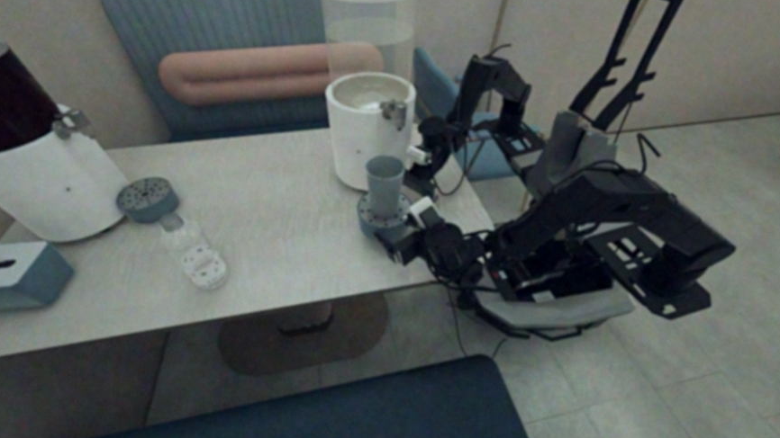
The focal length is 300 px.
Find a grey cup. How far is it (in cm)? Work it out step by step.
Position in the image: (378, 175)
Edges: (385, 154), (385, 217)
Size in the image = 217 − 154 = 63 px
Real size ≈ 12.6 cm
Depth = focal length × real size / size in the image = 300 × 12.6 / 63 = 60.0 cm
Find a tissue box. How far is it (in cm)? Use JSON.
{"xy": [58, 272], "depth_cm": 61.3}
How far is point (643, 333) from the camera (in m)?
1.326
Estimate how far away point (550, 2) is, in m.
1.599
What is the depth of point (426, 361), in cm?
123.9
